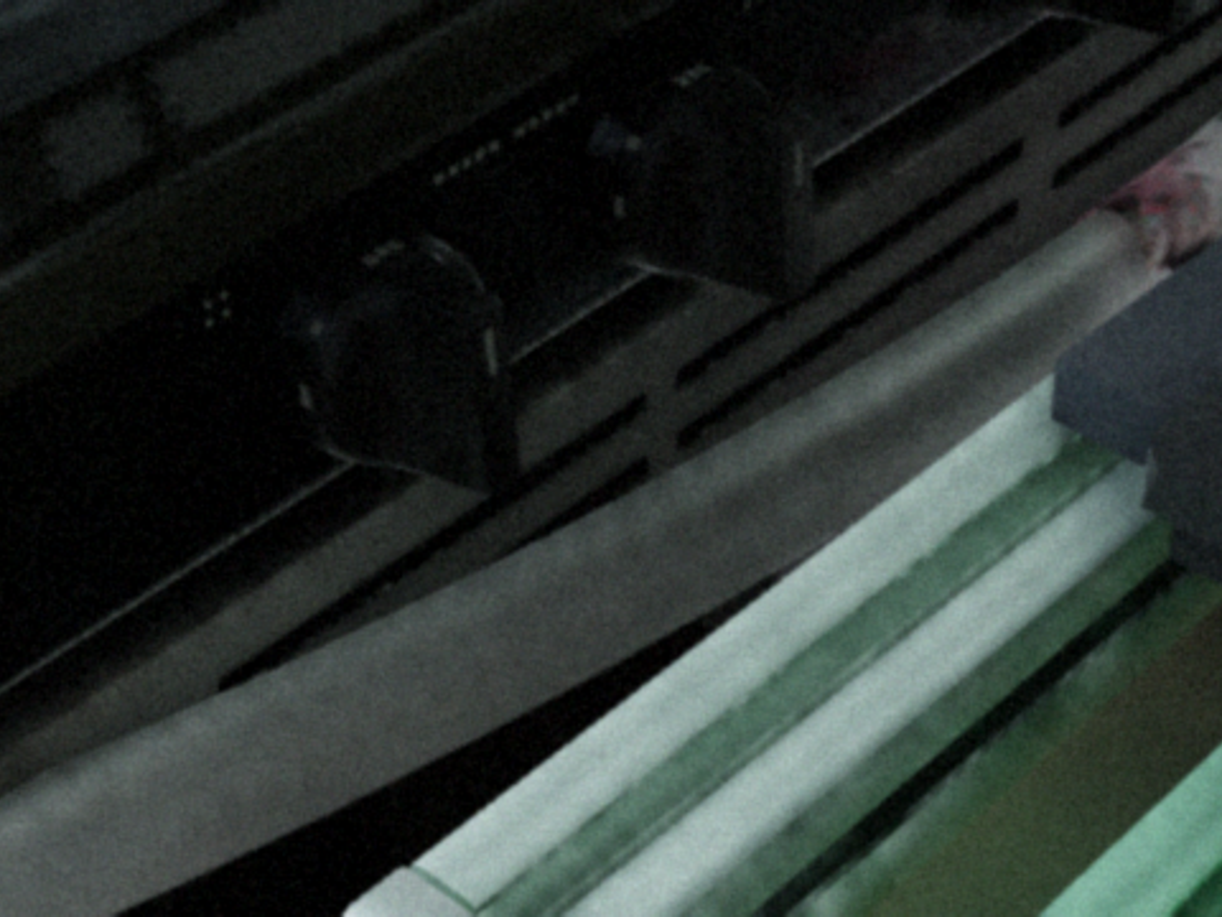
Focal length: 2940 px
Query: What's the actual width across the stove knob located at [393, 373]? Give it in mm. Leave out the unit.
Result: 50
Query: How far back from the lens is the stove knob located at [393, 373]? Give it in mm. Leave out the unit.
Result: 618
